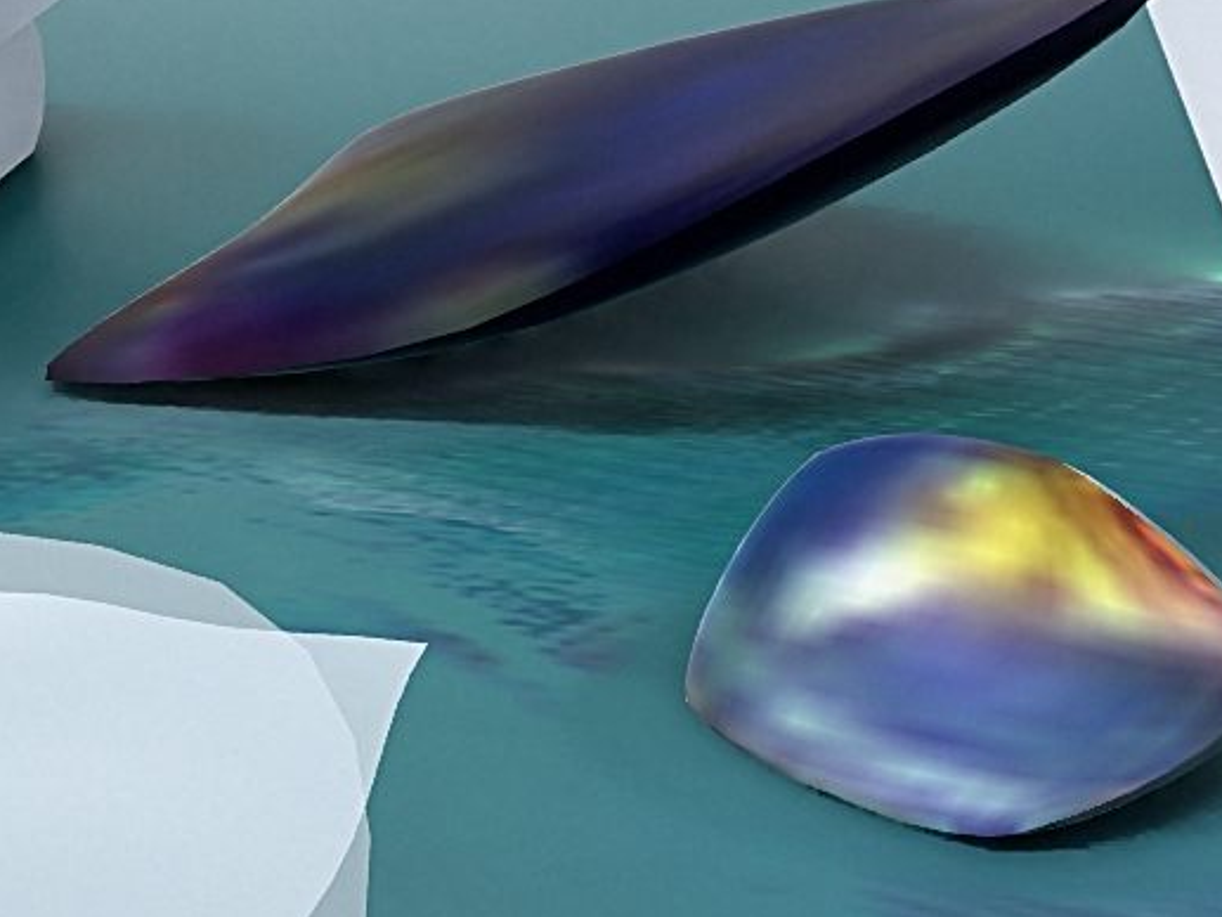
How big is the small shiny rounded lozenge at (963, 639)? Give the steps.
Real span ≈ 11.1 cm
Endpoints: (751, 524), (1195, 766)
Apparent span = √((1195 - 751)² + (766 - 524)²) = 506 px
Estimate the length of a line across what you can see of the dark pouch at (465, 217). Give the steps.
Real span ≈ 28.4 cm
Endpoints: (106, 316), (1096, 46)
Apparent span = √((1096 - 106)² + (316 - 46)²) = 1026 px
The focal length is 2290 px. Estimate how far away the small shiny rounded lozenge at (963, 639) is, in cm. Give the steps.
Depth = focal length × real span / apparent span = 2290 × 11.1 / 506 = 50.2 cm
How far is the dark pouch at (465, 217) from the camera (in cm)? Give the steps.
Depth = focal length × real span / apparent span = 2290 × 28.4 / 1026 = 63.4 cm
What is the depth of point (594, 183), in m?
0.634
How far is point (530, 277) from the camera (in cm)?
59.8
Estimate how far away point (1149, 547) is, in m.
0.471
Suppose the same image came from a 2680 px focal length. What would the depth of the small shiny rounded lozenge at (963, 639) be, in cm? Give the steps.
Depth = focal length × real span / apparent span = 2680 × 11.1 / 506 = 58.8 cm
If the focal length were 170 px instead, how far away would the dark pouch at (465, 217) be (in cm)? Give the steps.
Depth = focal length × real span / apparent span = 170 × 28.4 / 1026 = 4.7 cm
